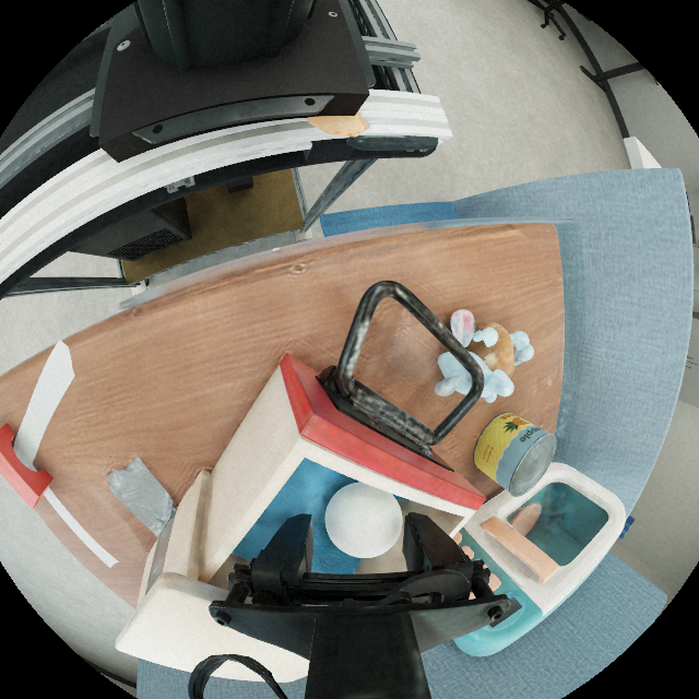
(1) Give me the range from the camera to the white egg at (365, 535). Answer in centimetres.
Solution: Approximately 11.4 cm.
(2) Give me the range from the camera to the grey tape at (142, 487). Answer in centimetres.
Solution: Approximately 14.5 cm.
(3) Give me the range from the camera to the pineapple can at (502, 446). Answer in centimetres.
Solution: Approximately 20.4 cm.
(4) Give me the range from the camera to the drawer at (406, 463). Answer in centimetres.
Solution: Approximately 10.0 cm.
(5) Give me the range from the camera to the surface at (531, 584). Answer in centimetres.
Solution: Approximately 14.6 cm.
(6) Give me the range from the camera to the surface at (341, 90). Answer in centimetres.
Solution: Approximately 10.4 cm.
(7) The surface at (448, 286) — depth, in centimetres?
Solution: Approximately 18.6 cm.
